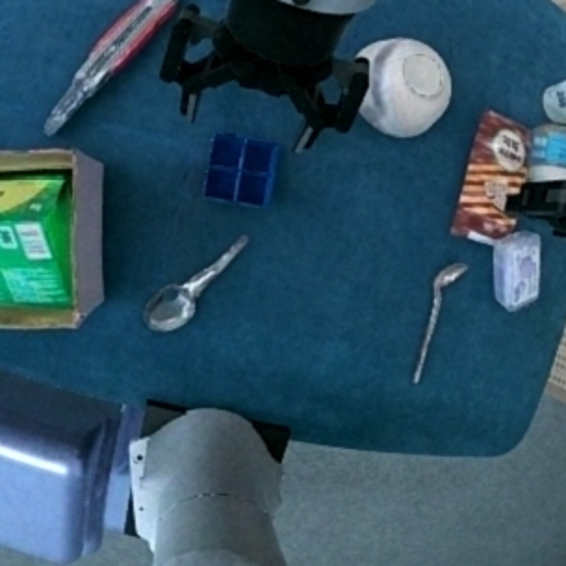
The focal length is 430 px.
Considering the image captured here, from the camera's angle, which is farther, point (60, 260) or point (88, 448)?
point (88, 448)

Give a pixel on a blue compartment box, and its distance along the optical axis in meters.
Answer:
(231, 158), 0.427 meters

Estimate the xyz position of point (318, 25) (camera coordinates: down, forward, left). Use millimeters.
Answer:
(-137, 203, -19)

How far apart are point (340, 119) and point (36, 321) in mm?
299

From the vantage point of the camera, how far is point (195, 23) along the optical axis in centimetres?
24.1

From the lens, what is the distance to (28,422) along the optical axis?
0.47 metres

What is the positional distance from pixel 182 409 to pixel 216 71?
36.0cm

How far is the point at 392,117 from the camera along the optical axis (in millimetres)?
437

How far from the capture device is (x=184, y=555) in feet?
0.89

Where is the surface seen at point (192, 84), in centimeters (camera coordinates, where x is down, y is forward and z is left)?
(-14.3, 28.7, 6.6)

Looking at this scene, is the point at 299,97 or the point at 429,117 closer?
the point at 299,97

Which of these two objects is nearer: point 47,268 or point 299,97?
point 299,97

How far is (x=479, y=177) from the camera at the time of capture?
0.47 meters

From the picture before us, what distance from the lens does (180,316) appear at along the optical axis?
45.5 cm

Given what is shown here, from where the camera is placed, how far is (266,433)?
1.596 feet

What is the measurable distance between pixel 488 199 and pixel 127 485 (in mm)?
893

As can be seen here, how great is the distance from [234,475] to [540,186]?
0.36 meters

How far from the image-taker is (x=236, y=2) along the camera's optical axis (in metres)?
0.21
